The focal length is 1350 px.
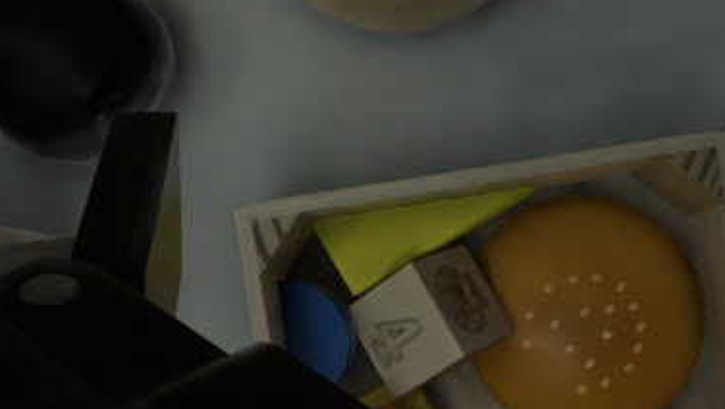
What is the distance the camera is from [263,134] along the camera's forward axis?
419mm

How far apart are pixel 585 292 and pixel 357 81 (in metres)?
0.096

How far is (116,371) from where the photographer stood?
0.333 feet

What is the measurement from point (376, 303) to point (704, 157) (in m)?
0.098

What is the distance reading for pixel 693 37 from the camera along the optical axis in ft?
1.365

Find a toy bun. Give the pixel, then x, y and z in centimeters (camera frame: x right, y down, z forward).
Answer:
(581,354), at (6.3, 4.3, 38.8)

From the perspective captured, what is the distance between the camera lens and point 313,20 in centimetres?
42.1

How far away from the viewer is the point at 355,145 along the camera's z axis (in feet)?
1.370

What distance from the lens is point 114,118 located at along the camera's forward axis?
0.486 feet

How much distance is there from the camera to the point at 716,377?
40.5cm

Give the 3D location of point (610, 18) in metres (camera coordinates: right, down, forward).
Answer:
(0.077, -0.058, 0.417)

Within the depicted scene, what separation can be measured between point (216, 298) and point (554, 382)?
0.105 meters

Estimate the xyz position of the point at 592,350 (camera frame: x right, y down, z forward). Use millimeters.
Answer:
(66, 42, 388)

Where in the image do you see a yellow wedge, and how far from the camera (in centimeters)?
(363, 259), 38.2 centimeters

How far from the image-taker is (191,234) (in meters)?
0.418

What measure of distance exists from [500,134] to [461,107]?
1.5 centimetres
